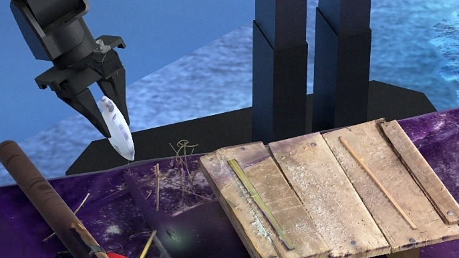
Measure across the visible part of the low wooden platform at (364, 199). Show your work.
Physical size: about 25.9 cm
Endpoints: (235, 229), (441, 182)
Size in the image = sqrt((441 - 235)^2 + (229 - 182)^2) = 211 px
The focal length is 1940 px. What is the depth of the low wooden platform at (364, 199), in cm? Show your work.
Distance from the camera = focal length * physical size / size in the image = 1940 * 25.9 / 211 = 238.1 cm
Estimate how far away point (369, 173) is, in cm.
230.4
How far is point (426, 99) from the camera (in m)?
3.127
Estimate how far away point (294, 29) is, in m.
2.615
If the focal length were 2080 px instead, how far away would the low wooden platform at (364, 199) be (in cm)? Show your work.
Distance from the camera = focal length * physical size / size in the image = 2080 * 25.9 / 211 = 255.3 cm
